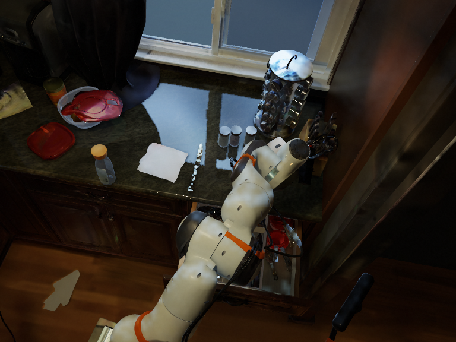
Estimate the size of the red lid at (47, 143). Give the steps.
Physical span ~ 15.8 cm
Edge pixels: (35, 153), (67, 128)
Span in the image = sqrt((67 - 35)**2 + (153 - 128)**2) = 41 px
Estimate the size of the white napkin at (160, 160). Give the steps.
Physical span ~ 15.4 cm
Edge pixels: (144, 155), (180, 167)
Span in the image = sqrt((180 - 144)**2 + (167 - 155)**2) = 38 px
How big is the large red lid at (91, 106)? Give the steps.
Physical span ~ 23.2 cm
Edge pixels: (61, 109), (122, 103)
Span in the image = sqrt((122 - 61)**2 + (109 - 103)**2) = 61 px
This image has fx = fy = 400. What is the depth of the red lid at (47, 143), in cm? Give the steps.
Distance from the camera = focal length * physical span / span in the image = 400 * 15.8 / 41 = 154.1 cm
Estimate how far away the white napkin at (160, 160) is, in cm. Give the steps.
Distance from the camera = focal length * physical span / span in the image = 400 * 15.4 / 38 = 162.1 cm
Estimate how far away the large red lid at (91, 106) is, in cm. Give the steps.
Distance from the camera = focal length * physical span / span in the image = 400 * 23.2 / 61 = 152.1 cm
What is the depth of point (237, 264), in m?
0.896
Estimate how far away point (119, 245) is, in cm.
207.2
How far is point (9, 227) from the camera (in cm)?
208.9
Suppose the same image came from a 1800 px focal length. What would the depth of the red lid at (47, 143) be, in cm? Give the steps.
Distance from the camera = focal length * physical span / span in the image = 1800 * 15.8 / 41 = 693.7 cm
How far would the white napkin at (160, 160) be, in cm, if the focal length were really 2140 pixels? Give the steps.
Distance from the camera = focal length * physical span / span in the image = 2140 * 15.4 / 38 = 867.3 cm
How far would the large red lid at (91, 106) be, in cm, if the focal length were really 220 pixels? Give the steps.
Distance from the camera = focal length * physical span / span in the image = 220 * 23.2 / 61 = 83.7 cm
